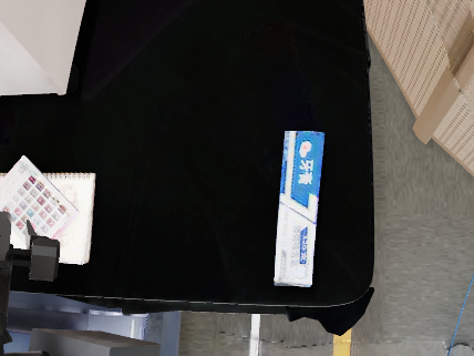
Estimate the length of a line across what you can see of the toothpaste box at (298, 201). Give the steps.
True span ≈ 23.3 cm
Edge pixels: (291, 285), (305, 130)
Span in pixels = √((305 - 291)² + (285 - 130)²) = 156 px
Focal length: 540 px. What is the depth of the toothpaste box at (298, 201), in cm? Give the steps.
Depth = focal length × true span / span in pixels = 540 × 23.3 / 156 = 80.7 cm
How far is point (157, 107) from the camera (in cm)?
87.1
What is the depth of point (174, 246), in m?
0.82
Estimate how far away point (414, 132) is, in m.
1.60
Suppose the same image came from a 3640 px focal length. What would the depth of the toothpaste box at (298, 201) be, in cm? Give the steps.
Depth = focal length × true span / span in pixels = 3640 × 23.3 / 156 = 543.7 cm
